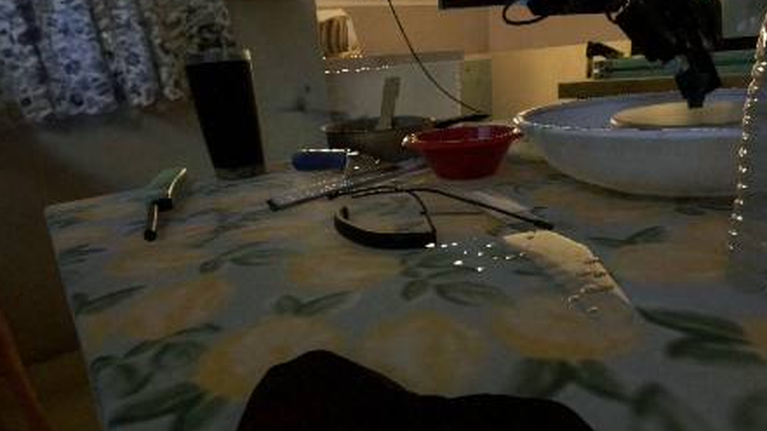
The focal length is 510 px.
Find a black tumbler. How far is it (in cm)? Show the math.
Position in the image: (233, 82)
Edges: (214, 50), (240, 180)
Apparent size = √((240 - 214)² + (180 - 50)²) = 133 px
True size ≈ 17.0 cm
Depth = focal length × true size / apparent size = 510 × 17.0 / 133 = 65.2 cm
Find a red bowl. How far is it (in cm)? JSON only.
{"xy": [461, 148], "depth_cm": 55.8}
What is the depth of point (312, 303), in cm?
31.7
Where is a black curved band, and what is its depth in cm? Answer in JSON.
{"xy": [416, 242], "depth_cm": 38.8}
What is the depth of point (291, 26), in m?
1.803
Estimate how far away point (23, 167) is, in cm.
143.5
